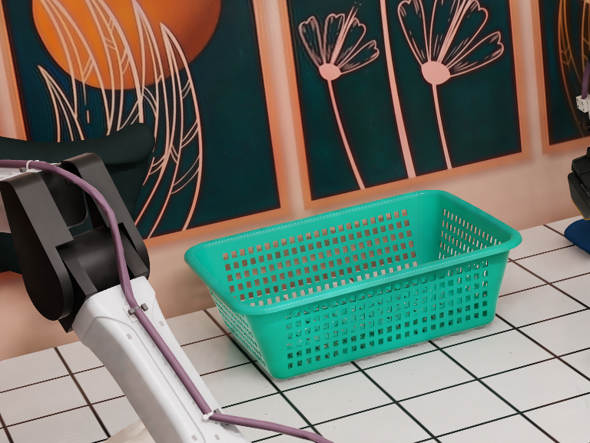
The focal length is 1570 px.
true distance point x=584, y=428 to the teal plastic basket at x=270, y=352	0.4 m
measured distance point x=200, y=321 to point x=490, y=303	0.4 m
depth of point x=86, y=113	1.9 m
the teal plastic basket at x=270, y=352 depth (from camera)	1.8 m
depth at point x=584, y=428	1.6 m
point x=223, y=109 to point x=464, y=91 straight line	0.3 m
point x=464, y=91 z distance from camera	2.1 m
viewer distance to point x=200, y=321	2.0 m
